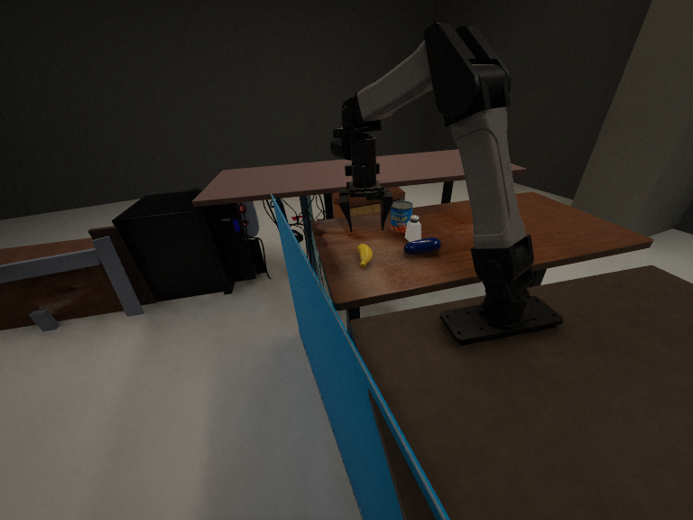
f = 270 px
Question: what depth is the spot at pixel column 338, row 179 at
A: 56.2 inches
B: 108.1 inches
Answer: A

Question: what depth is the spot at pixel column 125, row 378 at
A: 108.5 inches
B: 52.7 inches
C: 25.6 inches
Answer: B

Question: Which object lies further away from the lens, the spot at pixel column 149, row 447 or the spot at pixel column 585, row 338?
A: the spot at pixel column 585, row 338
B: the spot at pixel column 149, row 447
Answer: B

